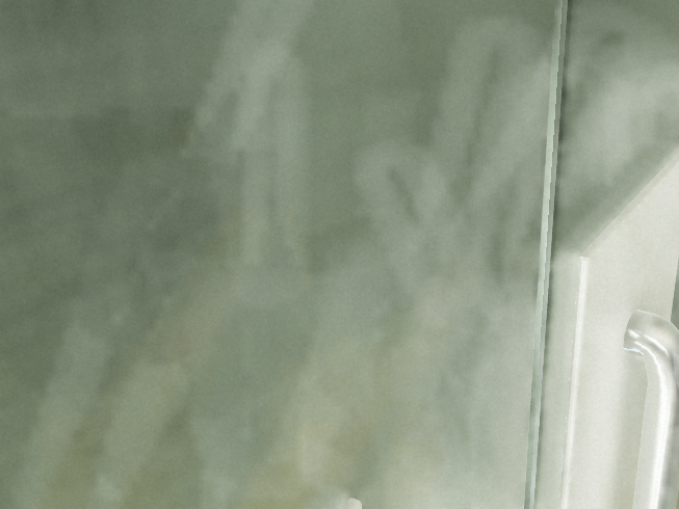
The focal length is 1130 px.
The distance from the camera to the surface at (454,85) exceeds that to the surface at (247,18) by 3.9 centimetres.
The estimated distance from the surface at (342,279) to the surface at (600,399) is 11.2 centimetres.
Measured from the camera, the farther of the surface at (600,399) and the surface at (504,460) is the surface at (600,399).
The surface at (550,368) is more remote from the camera than the surface at (342,279) by 7.2 centimetres.
The surface at (323,195) is at a depth of 12.2 centimetres.
From the surface at (454,85) to the surface at (323,195) it is 3.0 centimetres.
